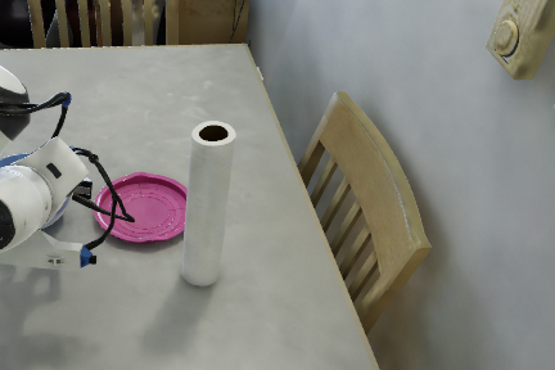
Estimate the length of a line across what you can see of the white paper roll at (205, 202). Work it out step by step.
Real size ≈ 5.9 cm
Endpoints: (186, 201), (227, 205)
Apparent size = √((227 − 186)² + (205 − 201)²) = 41 px
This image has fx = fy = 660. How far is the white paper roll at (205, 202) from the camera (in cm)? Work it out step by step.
Distance from the camera = focal length × real size ÷ apparent size = 660 × 5.9 ÷ 41 = 95.0 cm
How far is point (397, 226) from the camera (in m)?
1.025
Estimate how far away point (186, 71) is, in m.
1.504
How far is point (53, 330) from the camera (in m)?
0.974
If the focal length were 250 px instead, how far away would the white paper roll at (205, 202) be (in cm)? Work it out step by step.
Distance from the camera = focal length × real size ÷ apparent size = 250 × 5.9 ÷ 41 = 36.0 cm
